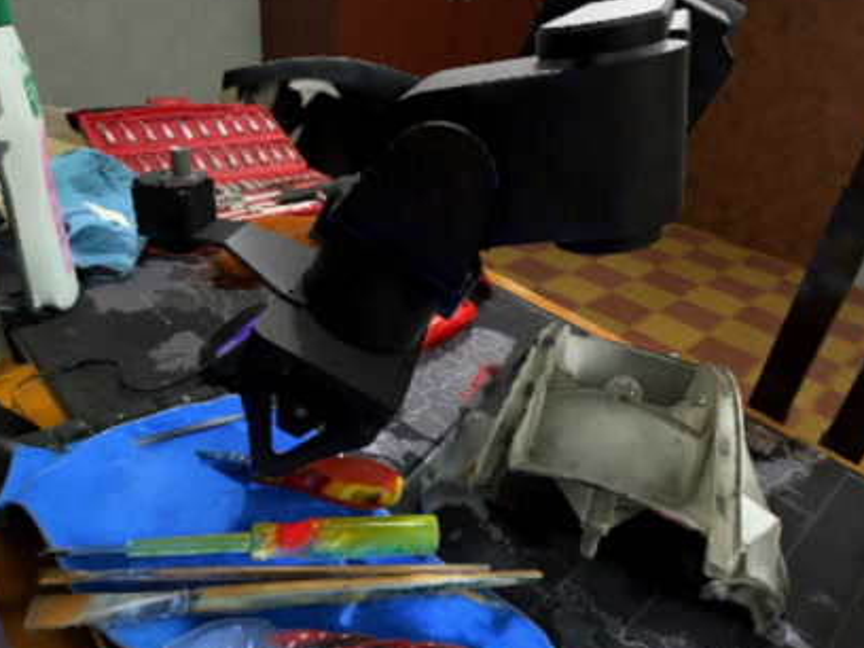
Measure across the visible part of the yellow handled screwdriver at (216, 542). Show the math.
Actual size ≈ 17.7 cm
Edge pixels: (38, 551), (437, 533)
Size in the image = √((437 - 38)² + (551 - 533)²) = 399 px
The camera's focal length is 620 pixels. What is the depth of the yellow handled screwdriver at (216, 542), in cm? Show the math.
Depth = focal length · actual size / size in the image = 620 · 17.7 / 399 = 27.5 cm
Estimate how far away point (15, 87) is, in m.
0.426
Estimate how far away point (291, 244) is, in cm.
28.4
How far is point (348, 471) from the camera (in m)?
0.318
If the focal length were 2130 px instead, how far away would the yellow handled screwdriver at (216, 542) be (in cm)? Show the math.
Depth = focal length · actual size / size in the image = 2130 · 17.7 / 399 = 94.5 cm
